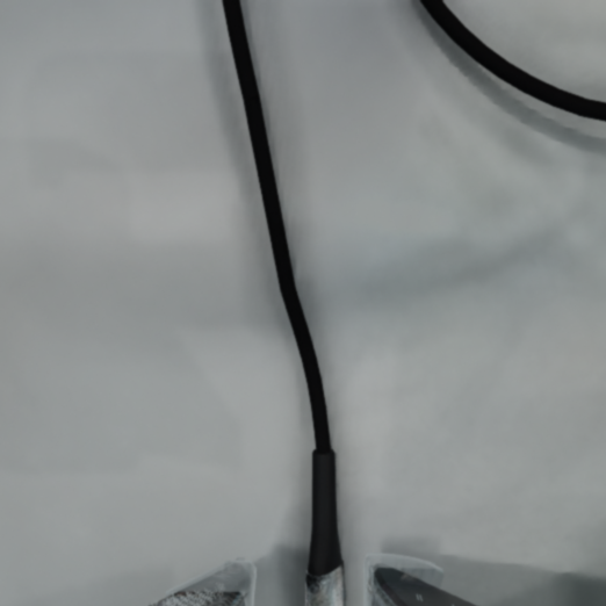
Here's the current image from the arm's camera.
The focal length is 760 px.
Could you work out how far sideways the hand has to go to line up with the black charging cable located at 242,38 (cm)?
Answer: 1.2 cm left.
How far must the jaws travel forward to reach the level of the black charging cable located at 242,38 (cm)?
Answer: About 2.4 cm.
Tell me whether the jaws would still fall short of the cable plug located at 329,592 once pushed 4 cm along their axis.
Answer: Nope.
How far must I push the gripper forward so the fingertips line up with the spot at pixel 278,287 (cm)?
Answer: About 3.4 cm.
Is the spot at pixel 199,558 to your left, gripper-wise?
Answer: Yep.
